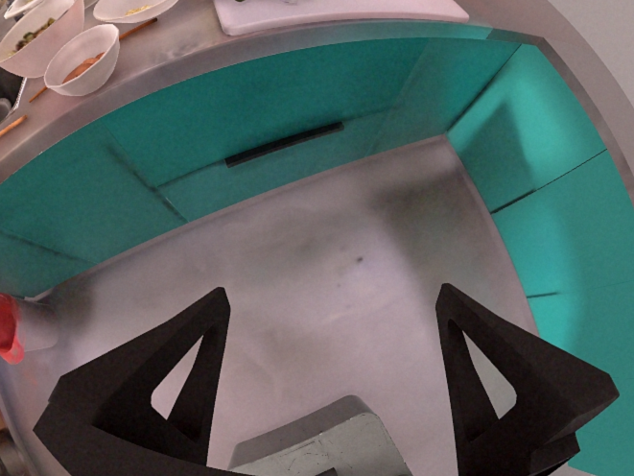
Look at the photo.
Tell me how far into the scene the teal cabinet drawer at (255, 178) sits, measured from the camera. I need it in cm.
80.7 cm

does the red tapered container at (31, 322) sit closer to the lens than the point at (153, 131) does
Return a boolean.
False

Pick the nearer of the point at (192, 169) and the point at (85, 51).
The point at (85, 51)

What's the z-distance of the point at (198, 82) from the camera (cm)?
38.8 cm

